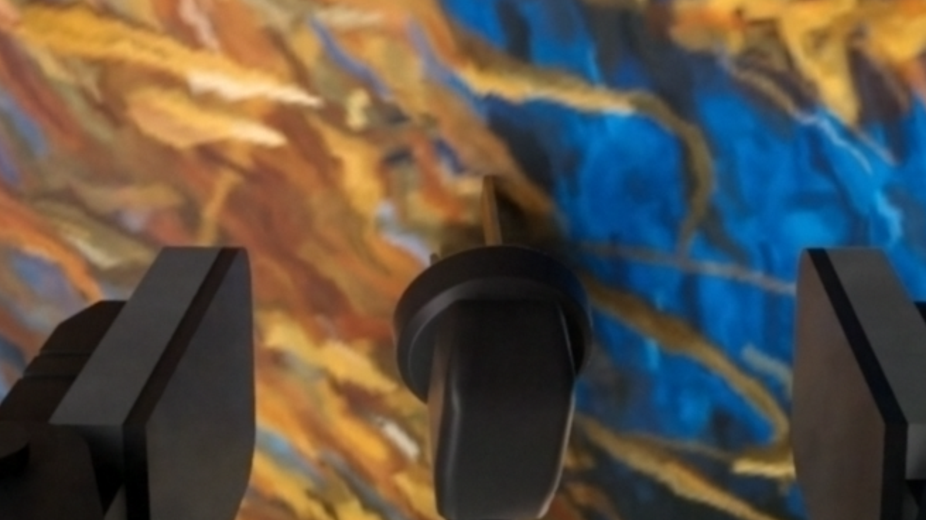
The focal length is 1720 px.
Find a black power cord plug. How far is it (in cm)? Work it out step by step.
Location: (491, 369)
Opposite edges: (425, 405), (585, 370)
Apparent size = √((585 − 425)² + (405 − 370)²) = 164 px
Real size ≈ 2.7 cm
Depth = focal length × real size ÷ apparent size = 1720 × 2.7 ÷ 164 = 28.3 cm
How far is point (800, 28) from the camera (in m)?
0.29
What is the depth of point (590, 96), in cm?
29.1
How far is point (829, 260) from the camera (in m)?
0.14
